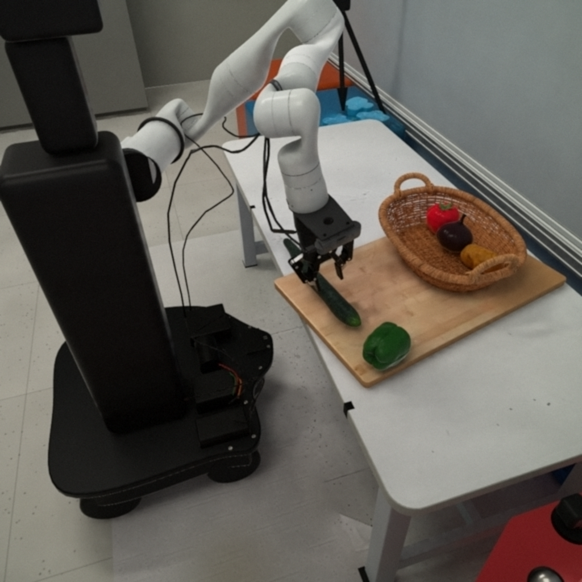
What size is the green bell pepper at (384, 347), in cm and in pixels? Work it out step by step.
True span ≈ 9.2 cm
Edge pixels: (369, 363), (404, 328)
Apparent span = √((404 - 369)² + (363 - 328)²) = 49 px
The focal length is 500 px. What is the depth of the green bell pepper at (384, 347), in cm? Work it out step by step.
Depth = focal length · true span / apparent span = 500 · 9.2 / 49 = 93.9 cm
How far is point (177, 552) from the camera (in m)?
1.217
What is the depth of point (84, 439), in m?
1.228
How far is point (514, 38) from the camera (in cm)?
143.3
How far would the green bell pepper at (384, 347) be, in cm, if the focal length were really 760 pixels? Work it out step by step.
Depth = focal length · true span / apparent span = 760 · 9.2 / 49 = 142.7 cm
